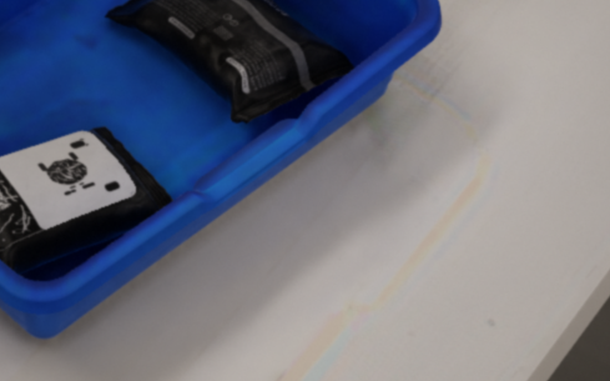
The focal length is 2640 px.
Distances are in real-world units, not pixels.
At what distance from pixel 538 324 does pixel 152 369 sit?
21.5 centimetres

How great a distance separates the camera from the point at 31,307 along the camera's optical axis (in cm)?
135.7

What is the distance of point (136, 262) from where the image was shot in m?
1.433

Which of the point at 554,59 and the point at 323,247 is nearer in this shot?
the point at 323,247

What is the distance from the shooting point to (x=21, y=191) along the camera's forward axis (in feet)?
4.703

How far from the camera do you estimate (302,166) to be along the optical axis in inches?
59.88

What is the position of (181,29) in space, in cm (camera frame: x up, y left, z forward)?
(9.4, 7.2, 153.7)

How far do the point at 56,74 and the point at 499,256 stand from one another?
0.927 feet

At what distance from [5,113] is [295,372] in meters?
0.241

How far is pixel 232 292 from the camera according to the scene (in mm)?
1462

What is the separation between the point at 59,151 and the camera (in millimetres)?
1461

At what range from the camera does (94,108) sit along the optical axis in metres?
1.535

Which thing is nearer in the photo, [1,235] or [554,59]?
[1,235]

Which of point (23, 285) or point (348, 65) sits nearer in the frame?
point (23, 285)

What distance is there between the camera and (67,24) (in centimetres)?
157.4

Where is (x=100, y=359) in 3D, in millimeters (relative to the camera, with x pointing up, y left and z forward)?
(-91, 111, 1429)

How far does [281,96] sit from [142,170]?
0.094 m
